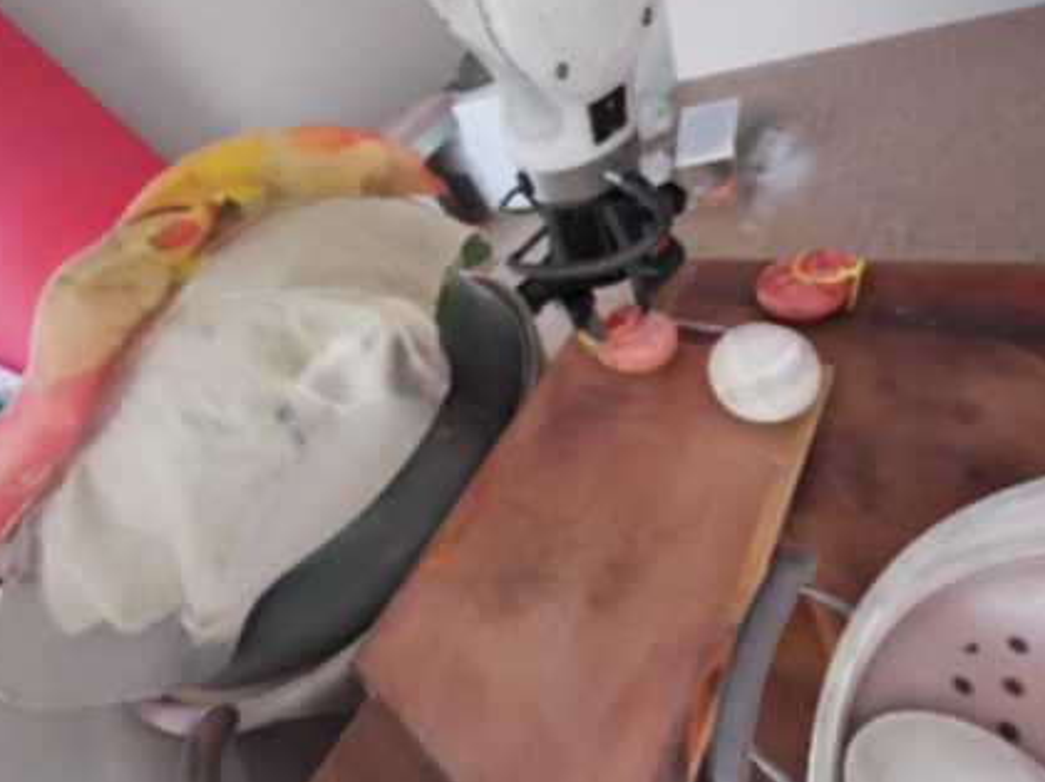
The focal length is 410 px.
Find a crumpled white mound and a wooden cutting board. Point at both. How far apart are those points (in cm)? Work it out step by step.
Crumpled white mound: pixel (269, 386), depth ≈ 30.9 cm
Wooden cutting board: pixel (537, 621), depth ≈ 30.7 cm
Offset across the image ≈ 26.9 cm
Depth offset = 30.9 - 30.7 = 0.2 cm
Distance = √(offset across the image² + depth offset²) = √(26.9² + 0.2²) = 26.9 cm
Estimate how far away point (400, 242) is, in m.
0.410
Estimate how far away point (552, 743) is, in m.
0.260
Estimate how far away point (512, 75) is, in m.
0.229
